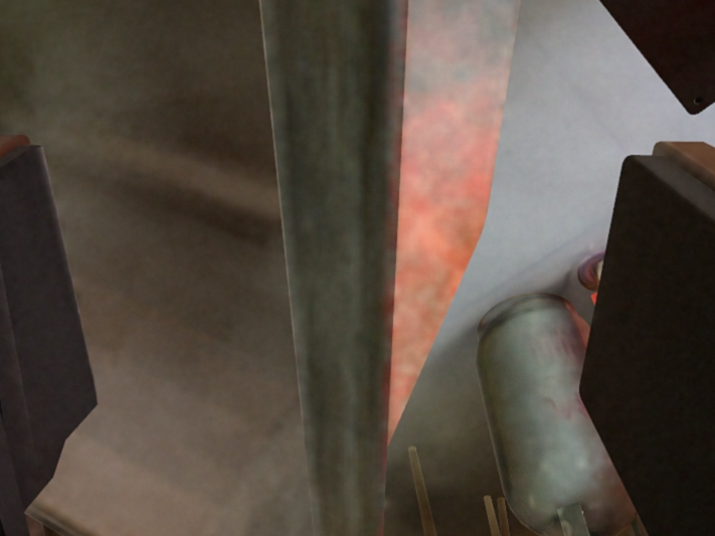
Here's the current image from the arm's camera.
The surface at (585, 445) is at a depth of 135 cm.
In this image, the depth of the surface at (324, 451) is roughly 10 cm.
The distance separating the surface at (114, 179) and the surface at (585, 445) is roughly 125 cm.
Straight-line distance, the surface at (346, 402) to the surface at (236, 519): 13 cm.
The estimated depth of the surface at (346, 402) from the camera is 8 cm.
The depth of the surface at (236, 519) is 20 cm.
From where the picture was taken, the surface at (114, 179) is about 31 cm away.
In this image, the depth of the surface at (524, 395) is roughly 148 cm.
